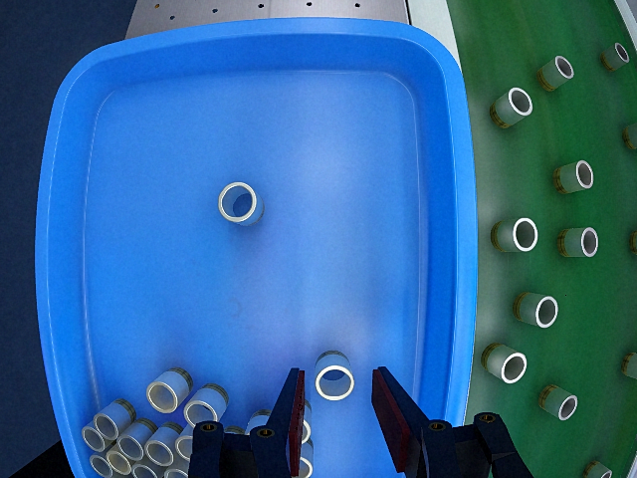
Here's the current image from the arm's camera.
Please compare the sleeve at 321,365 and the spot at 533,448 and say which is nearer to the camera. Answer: the sleeve at 321,365
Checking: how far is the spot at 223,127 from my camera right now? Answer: 21.2 cm
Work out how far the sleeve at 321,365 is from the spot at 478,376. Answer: 13.0 cm
